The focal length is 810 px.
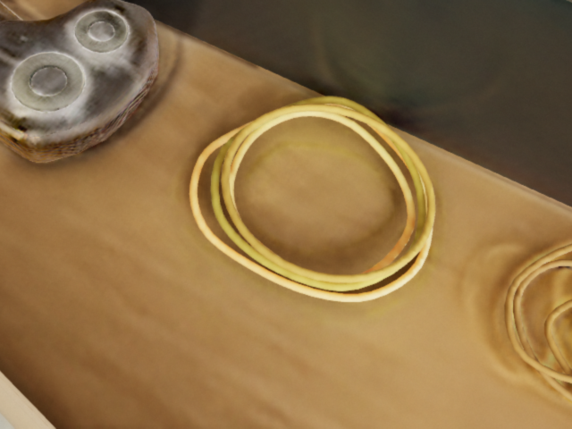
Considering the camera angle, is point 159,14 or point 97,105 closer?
point 97,105

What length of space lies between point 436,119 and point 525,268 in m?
0.045

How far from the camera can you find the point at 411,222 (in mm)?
209

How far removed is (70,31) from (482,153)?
0.381 feet

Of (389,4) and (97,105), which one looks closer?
(389,4)

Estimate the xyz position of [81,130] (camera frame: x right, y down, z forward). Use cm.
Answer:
(-5.3, -2.2, 20.9)

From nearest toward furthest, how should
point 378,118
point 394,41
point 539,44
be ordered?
point 539,44 < point 394,41 < point 378,118

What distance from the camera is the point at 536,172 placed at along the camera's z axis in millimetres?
215

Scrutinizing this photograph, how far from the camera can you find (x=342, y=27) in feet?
0.666

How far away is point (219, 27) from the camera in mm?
227

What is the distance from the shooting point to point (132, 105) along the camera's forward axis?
219 mm

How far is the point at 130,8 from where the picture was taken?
0.226 meters

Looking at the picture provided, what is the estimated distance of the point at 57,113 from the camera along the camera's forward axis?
210 millimetres

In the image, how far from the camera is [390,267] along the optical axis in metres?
0.198

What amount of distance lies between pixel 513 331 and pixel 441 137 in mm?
57

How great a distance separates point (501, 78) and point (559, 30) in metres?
0.022

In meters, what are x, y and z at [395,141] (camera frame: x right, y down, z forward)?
(0.029, -0.019, 0.216)
